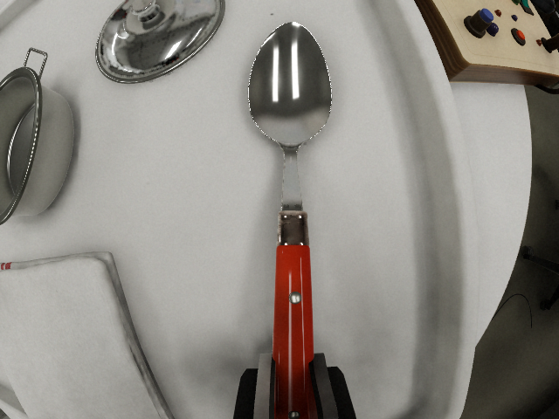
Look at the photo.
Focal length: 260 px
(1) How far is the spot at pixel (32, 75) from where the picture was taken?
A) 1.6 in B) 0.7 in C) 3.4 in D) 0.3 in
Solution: C
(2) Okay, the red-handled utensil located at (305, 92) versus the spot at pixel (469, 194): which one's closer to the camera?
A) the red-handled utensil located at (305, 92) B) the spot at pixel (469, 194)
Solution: B
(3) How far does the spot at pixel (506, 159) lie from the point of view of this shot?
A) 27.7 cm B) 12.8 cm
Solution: B
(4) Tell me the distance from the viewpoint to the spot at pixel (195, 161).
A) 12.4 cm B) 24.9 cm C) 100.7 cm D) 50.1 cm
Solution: A
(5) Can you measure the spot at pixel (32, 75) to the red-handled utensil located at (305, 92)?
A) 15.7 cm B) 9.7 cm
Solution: A
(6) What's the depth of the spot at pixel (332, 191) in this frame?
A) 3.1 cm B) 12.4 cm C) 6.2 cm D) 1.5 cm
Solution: B
